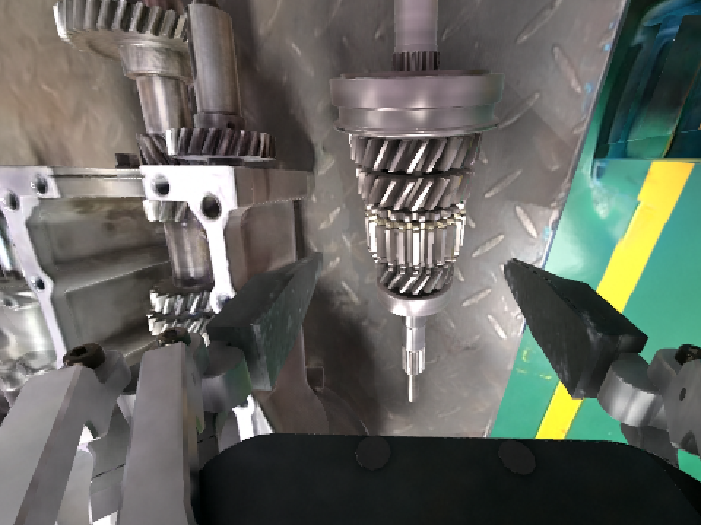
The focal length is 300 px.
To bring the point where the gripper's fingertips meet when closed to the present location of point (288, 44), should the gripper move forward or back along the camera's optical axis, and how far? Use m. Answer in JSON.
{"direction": "forward", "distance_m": 0.064}

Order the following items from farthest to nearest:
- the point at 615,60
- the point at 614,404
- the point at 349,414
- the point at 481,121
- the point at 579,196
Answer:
the point at 579,196 > the point at 615,60 > the point at 349,414 > the point at 481,121 > the point at 614,404

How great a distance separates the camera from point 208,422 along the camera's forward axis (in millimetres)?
69

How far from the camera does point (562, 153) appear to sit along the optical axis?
0.152 m

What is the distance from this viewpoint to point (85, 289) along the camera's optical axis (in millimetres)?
206

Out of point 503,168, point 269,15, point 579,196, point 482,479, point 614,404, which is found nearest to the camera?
point 482,479

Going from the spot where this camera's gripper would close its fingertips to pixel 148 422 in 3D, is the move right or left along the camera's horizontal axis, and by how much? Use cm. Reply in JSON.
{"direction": "left", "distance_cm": 5.3}

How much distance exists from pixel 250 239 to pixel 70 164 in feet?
0.879

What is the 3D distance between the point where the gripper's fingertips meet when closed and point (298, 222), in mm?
134

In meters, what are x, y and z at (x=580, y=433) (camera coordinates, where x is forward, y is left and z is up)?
(1.000, -0.864, -0.639)

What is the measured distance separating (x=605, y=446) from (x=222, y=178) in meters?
0.138

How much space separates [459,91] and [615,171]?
879mm

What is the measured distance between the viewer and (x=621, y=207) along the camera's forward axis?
697 millimetres

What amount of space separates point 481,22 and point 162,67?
0.169 metres

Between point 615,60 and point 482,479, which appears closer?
point 482,479

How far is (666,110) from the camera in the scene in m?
0.592

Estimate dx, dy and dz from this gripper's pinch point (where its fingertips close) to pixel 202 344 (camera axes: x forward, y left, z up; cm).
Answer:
(-6.3, 5.8, -1.9)

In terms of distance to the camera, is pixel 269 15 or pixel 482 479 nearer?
pixel 482 479

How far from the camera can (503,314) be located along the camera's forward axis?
20.2 cm

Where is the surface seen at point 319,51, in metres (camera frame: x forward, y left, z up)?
(0.187, 0.016, 0.127)

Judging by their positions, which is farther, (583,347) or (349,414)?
(349,414)

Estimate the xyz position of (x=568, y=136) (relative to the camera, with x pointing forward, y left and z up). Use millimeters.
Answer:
(148, -120, 69)

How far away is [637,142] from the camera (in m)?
0.514

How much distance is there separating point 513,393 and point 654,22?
1.116 meters

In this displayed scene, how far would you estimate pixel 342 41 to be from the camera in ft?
0.589

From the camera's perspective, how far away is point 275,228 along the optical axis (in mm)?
177

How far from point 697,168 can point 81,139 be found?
3.646ft
